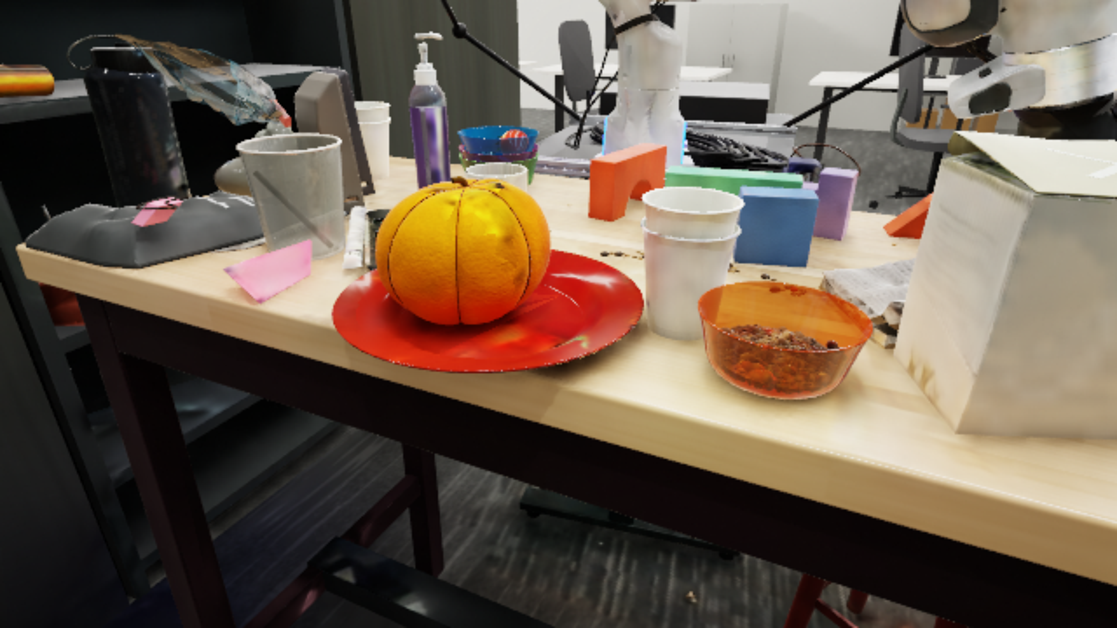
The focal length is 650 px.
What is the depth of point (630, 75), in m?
1.120
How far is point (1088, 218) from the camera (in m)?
0.353
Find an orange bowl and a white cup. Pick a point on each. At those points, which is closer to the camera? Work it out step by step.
Orange bowl: at (805, 368), depth ≈ 42.2 cm
White cup: at (702, 204), depth ≈ 54.4 cm
Depths: 42.2 < 54.4
Closer: orange bowl
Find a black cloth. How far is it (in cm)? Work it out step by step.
Position in the image: (185, 220)
Edges: (140, 204), (146, 266)
Size in the image = √((146 − 140)² + (266 − 204)²) = 62 px
Actual size ≈ 6.4 cm
Depth = focal length × actual size ÷ size in the image = 650 × 6.4 ÷ 62 = 67.1 cm
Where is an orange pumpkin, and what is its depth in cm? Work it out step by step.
Position in the image: (437, 264)
Edges: (375, 250), (551, 250)
Size in the image = 551 − 375 = 176 px
Actual size ≈ 13.8 cm
Depth = focal length × actual size ÷ size in the image = 650 × 13.8 ÷ 176 = 51.0 cm
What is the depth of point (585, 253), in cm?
72.0
